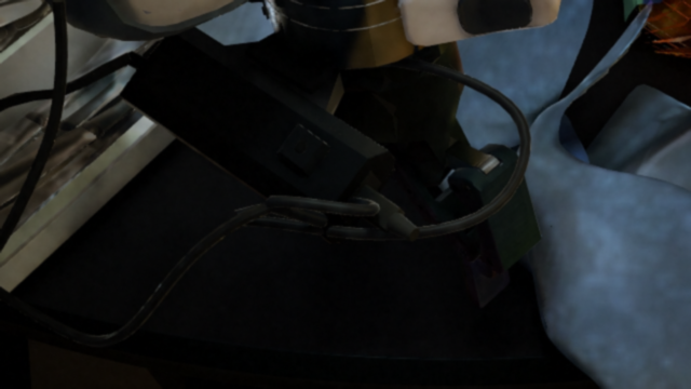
Which one's further back, the cutlery tray at (110, 175) or the spot at (23, 192)? Reply in plain English.

Of the cutlery tray at (110, 175) and the spot at (23, 192), the more distant from the viewpoint is the cutlery tray at (110, 175).

What distance separates the spot at (148, 205) from the camera? Roughly is fine. Reply in plain English.

The scene depth at the spot at (148, 205) is 4 ft.

Guess how far the spot at (77, 131) is from the lens. Roughly is fine. Reply in plain English.

The scene depth at the spot at (77, 131) is 4 ft.

What depth would a depth sensor at the camera report for the spot at (620, 211)? Roughly is fine. Reply in plain English.

The spot at (620, 211) lies at roughly 4 ft from the camera.

Could you estimate how far the spot at (344, 335) is from the camera? Roughly is fine. Reply in plain English.

The depth of the spot at (344, 335) is 4 ft.

What depth does the camera see the spot at (349, 148) at? Roughly is fine. Reply in plain English.

The estimated depth of the spot at (349, 148) from the camera is 4 ft.

camera to the spot at (104, 337) distance pls
Roughly is fine. Reply in plain English.

In camera coordinates, the spot at (104, 337) has a depth of 4 ft.

